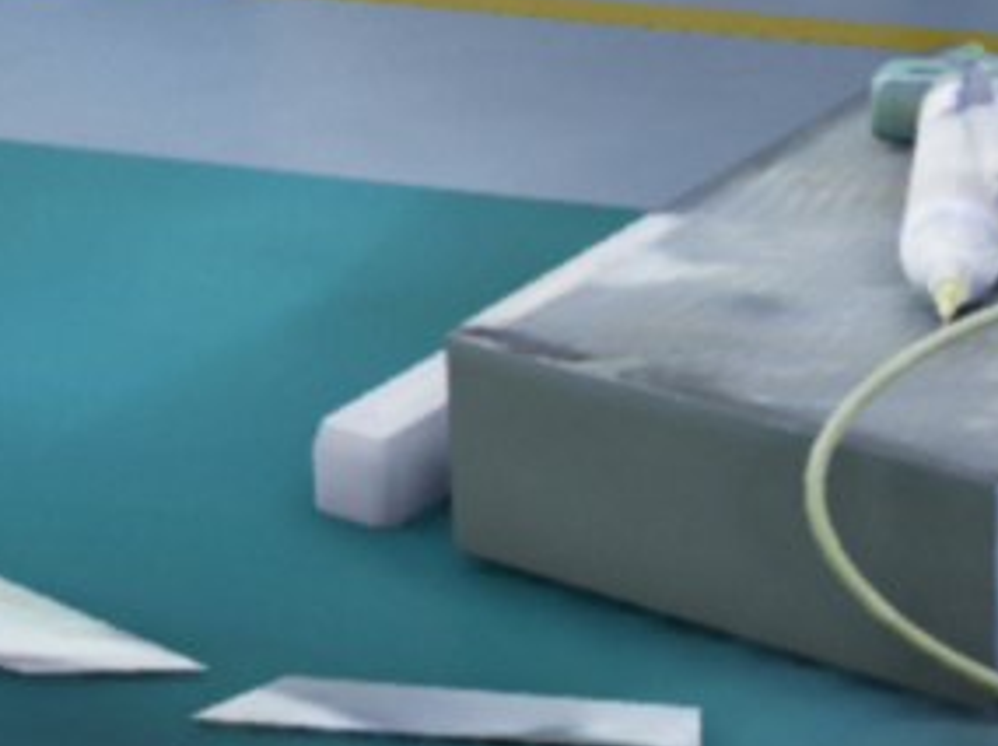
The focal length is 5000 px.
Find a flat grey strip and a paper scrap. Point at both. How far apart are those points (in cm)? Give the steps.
Flat grey strip: pixel (534, 716), depth ≈ 114.4 cm
Paper scrap: pixel (43, 639), depth ≈ 119.6 cm
Gap in the image plane ≈ 11.3 cm
Depth gap = 119.6 − 114.4 = 5.2 cm
Distance = √(gap in the image plane² + depth gap²) = √(11.3² + 5.2²) = 12.4 cm
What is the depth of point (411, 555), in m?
1.229
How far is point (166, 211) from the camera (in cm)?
144.2
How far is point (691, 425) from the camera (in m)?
1.159
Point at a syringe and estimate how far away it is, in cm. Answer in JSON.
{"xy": [971, 232], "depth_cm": 118.3}
